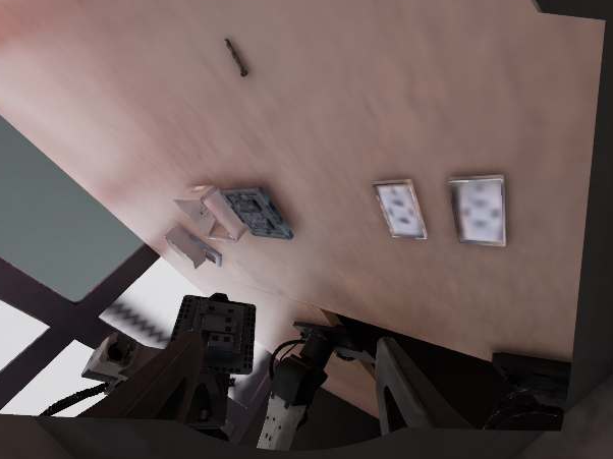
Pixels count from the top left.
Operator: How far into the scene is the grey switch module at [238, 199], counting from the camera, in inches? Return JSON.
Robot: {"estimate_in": 13.8}
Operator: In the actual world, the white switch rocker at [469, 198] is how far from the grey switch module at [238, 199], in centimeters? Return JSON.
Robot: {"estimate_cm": 25.9}
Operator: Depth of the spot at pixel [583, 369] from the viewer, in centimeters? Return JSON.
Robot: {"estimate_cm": 1.4}
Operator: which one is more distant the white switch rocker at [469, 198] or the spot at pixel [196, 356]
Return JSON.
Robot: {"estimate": "white switch rocker at [469, 198]"}
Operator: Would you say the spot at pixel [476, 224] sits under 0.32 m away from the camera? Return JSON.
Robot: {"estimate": true}
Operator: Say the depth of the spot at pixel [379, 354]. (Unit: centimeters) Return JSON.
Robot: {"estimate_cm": 9.9}
